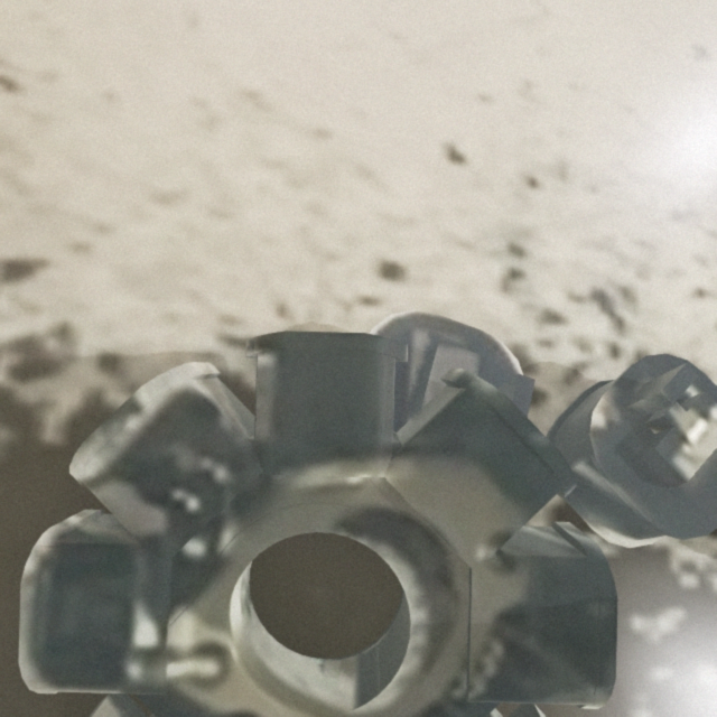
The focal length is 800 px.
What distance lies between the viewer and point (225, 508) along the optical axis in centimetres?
10.7

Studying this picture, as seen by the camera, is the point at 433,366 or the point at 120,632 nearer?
the point at 120,632

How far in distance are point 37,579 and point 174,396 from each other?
1.18 inches

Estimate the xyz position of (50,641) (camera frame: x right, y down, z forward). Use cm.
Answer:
(-4.0, 3.7, 10.5)

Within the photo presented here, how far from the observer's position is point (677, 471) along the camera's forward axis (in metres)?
0.138

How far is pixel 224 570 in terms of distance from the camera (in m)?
0.106

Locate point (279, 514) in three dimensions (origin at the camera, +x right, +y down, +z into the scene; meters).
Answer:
(-0.011, 0.021, 0.106)

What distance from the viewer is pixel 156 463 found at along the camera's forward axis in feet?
0.344

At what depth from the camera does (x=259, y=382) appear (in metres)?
0.106

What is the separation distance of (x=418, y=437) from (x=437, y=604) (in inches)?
0.88

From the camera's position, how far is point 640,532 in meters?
0.150

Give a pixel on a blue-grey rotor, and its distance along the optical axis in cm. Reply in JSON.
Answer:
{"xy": [180, 449], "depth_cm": 10.5}

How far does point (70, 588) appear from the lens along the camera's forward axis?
10.5 centimetres

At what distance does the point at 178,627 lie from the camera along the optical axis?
0.106 m

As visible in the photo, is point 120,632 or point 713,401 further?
point 713,401

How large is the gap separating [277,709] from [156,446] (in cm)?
3.9

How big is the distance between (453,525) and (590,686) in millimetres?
28
